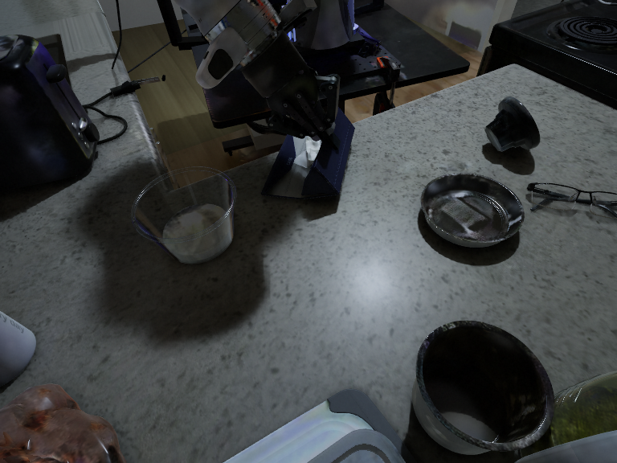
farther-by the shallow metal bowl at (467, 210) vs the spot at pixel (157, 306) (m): 0.068
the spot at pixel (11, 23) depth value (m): 1.124
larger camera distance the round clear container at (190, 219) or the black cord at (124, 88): black cord
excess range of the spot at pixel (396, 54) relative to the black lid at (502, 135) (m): 0.305
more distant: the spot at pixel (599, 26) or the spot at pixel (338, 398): spot at pixel (599, 26)
